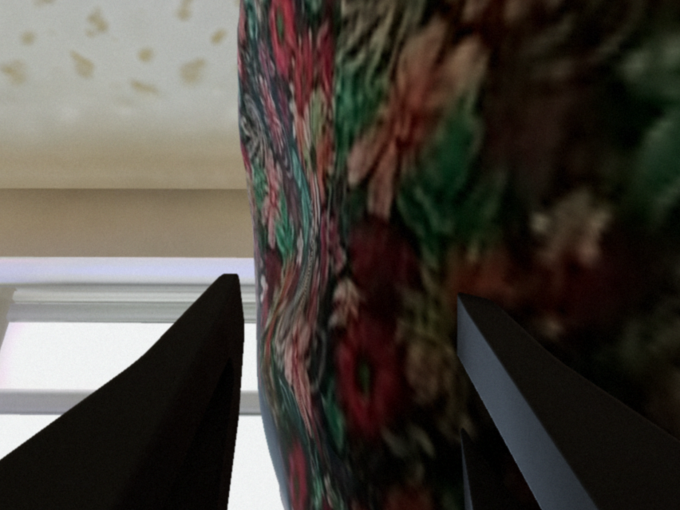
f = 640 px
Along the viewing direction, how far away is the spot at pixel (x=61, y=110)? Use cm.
174.2 cm.
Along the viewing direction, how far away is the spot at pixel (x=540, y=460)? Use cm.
6.8 cm.
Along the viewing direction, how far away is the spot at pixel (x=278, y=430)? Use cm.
18.8 cm.
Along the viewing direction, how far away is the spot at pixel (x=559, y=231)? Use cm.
9.5 cm.
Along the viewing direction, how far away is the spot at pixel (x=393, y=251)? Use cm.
11.2 cm.
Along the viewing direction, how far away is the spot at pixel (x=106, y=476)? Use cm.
5.8 cm.
